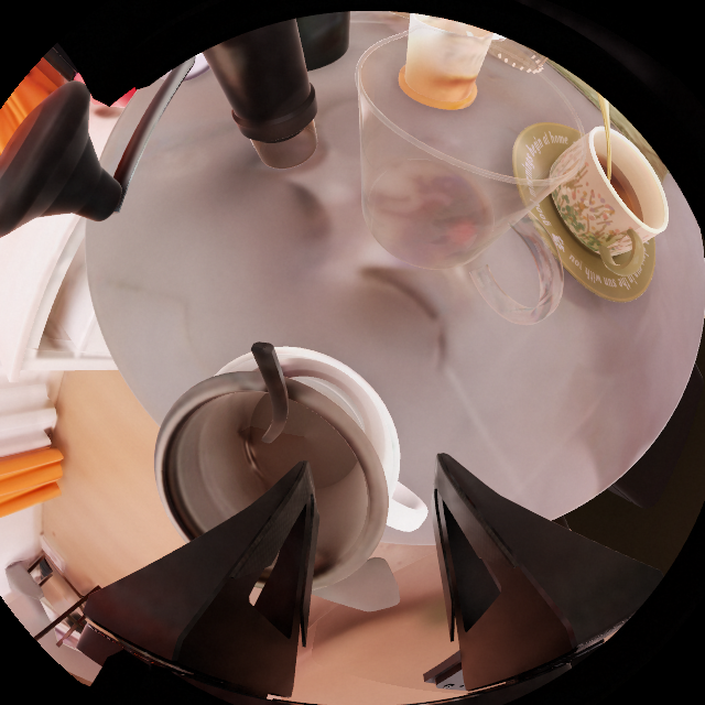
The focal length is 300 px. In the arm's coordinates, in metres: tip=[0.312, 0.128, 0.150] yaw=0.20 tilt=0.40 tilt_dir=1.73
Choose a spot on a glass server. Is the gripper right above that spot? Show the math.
Glass server: pixel (454, 111)
Going straight down, the gripper lands at: (368, 427)
Gap right in the picture ≈ 0.065 m
Gap up in the picture ≈ 0.186 m
Picture right, in the arm's axes = (cos(yaw), sin(yaw)) = (cos(0.20), sin(0.20)) = (0.980, 0.199)
Picture up, in the arm's axes = (-sin(yaw), cos(yaw)) = (-0.199, 0.980)
Move = gap right × picture right + gap up × picture up = 0.065 × (0.980, 0.199) + 0.186 × (-0.199, 0.980) = (0.027, 0.195) m
Goal = tip + move = (0.312, 0.128) + (0.027, 0.195) = (0.339, 0.323) m
Distance to move = √(0.027² + 0.195²) = 0.197 m
Lined up (within 0.02 m)? 0.197 ≥ 0.02, so no
